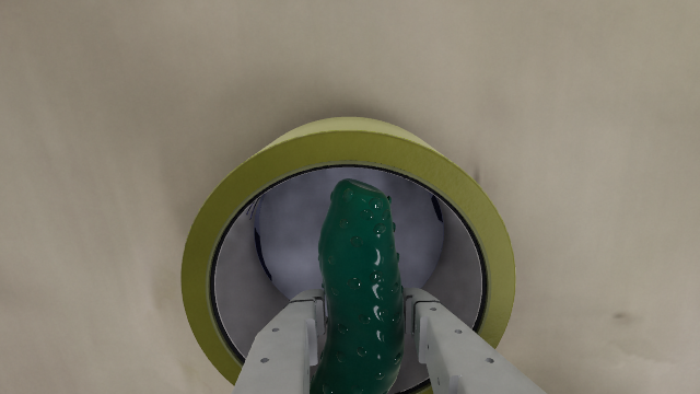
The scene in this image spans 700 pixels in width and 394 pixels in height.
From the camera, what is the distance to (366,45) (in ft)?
0.411

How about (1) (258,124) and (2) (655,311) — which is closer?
(1) (258,124)

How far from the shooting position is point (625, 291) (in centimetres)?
15.5

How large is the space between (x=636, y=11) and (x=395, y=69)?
8.5cm

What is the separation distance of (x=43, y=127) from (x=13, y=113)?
0.037ft

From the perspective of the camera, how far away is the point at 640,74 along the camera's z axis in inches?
5.04

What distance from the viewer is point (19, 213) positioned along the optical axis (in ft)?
0.473

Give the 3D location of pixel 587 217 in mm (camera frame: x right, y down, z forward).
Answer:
(98, 8, 145)

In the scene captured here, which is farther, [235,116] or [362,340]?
[235,116]

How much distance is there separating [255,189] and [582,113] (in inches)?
4.85

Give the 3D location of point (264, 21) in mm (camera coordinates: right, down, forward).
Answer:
(-30, -62, 123)

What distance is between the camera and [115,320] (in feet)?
0.523

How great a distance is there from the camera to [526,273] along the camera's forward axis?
0.152m

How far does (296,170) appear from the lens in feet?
0.298

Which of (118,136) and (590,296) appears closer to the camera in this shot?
(118,136)

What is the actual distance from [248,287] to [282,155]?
64mm

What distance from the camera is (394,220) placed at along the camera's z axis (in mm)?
142

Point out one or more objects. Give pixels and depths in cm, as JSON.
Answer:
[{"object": "green cucumber", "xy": [347, 244], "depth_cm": 8.3}]
